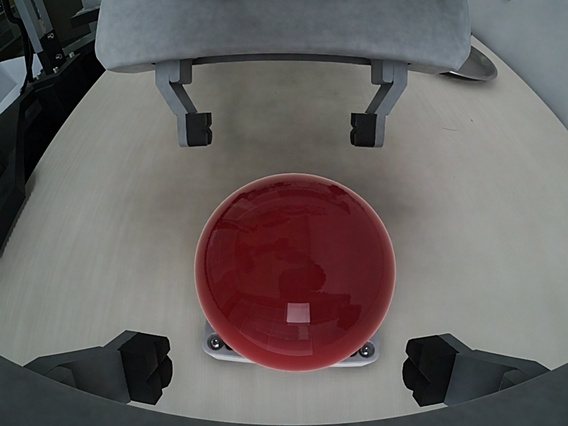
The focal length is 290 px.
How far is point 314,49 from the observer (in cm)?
11.9

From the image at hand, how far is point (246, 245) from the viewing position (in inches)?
3.84

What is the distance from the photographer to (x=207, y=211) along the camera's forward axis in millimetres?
192

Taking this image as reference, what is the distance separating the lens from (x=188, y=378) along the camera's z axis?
0.426ft

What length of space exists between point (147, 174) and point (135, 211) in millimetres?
36

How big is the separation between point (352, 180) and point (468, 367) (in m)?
0.161

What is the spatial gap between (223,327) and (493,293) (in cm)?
17.1

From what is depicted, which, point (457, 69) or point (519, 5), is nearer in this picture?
point (457, 69)

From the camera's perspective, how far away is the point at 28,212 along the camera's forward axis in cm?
19.2

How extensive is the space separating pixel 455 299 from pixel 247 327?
13.4 cm

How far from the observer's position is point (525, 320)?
14.0cm

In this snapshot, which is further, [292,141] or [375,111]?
[292,141]

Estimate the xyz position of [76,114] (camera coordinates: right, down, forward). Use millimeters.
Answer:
(-251, -119, 275)

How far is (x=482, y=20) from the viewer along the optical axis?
0.426 m

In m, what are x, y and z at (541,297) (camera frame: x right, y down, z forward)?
(0.188, 0.062, 0.147)

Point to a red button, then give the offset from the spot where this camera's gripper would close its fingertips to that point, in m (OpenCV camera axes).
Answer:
(291, 235), offset (0.001, -0.040, 0.012)

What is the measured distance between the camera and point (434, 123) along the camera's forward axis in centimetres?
25.4

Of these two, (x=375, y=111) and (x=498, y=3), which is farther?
(x=498, y=3)
